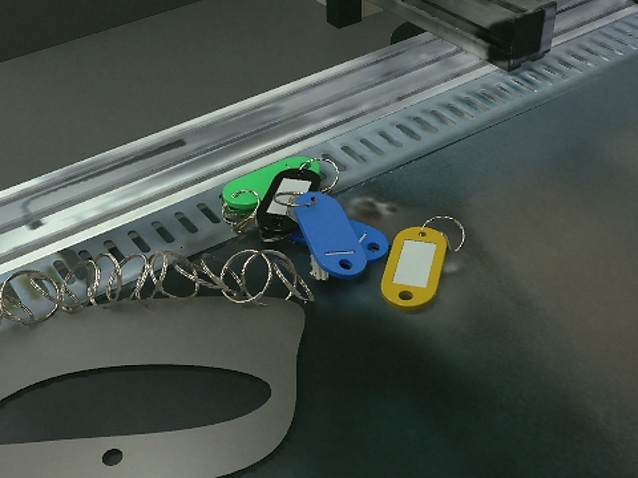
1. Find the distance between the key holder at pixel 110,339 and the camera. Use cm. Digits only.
31.0
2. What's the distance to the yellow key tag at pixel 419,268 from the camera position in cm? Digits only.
33.4
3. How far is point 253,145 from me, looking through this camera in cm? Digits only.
41.7
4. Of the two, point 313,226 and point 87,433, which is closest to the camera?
point 87,433
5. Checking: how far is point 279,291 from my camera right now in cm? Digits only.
33.0
